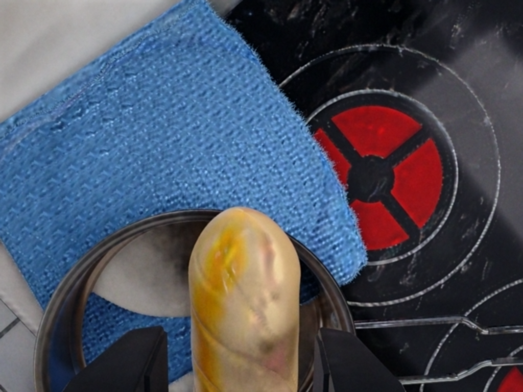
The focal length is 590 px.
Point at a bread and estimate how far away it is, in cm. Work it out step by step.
Location: (247, 321)
Opposite edges: (190, 299), (299, 299)
Size in the image = 299 - 190 = 109 px
True size ≈ 3.0 cm
Depth = focal length * true size / size in the image = 590 * 3.0 / 109 = 16.2 cm
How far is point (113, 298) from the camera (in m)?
0.202
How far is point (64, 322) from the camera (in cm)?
19.0
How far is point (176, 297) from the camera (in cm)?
20.3
